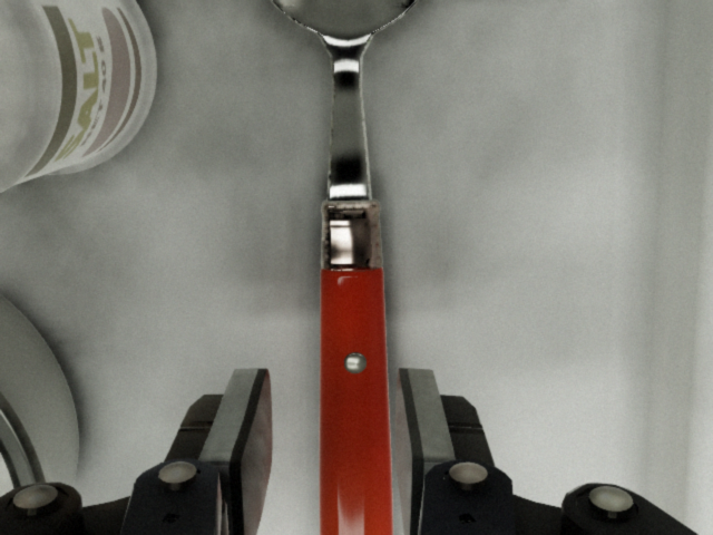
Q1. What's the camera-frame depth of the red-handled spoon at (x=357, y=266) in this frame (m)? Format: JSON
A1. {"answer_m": 0.17}

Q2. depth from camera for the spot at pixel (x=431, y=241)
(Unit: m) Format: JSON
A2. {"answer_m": 0.18}

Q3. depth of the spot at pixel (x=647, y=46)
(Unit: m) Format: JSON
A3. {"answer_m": 0.16}

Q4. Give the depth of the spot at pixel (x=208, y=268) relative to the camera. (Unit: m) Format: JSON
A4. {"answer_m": 0.18}

